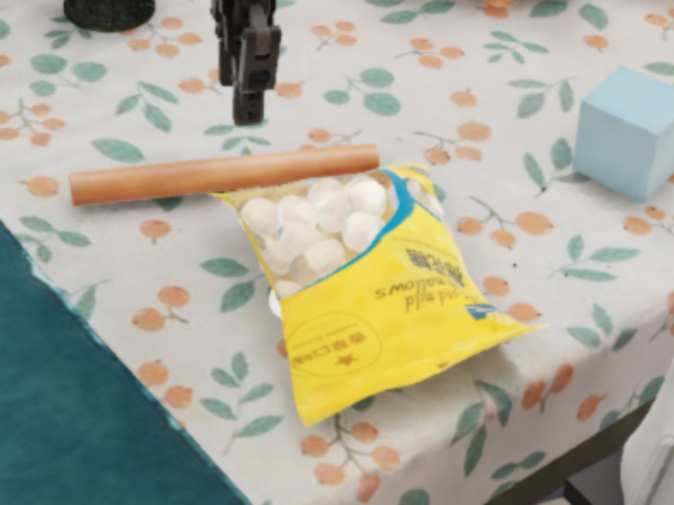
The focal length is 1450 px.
how far away is the wooden rod at x=109, y=192 from the camera in this shot
Report lengths in cm.
110.0 cm

Compute the depth of the blue cube at x=645, y=119 in camera coordinates. Report lengths in cm.
112.4 cm

If I drew a straight line from the surface at x=50, y=68 to the black mesh pen cup at x=106, y=4, how long would it be in cm?
11.2 cm

Please give distance of the wooden rod at x=109, y=192 from the blue cube at x=645, y=119. Report lengths in cm.
41.5 cm

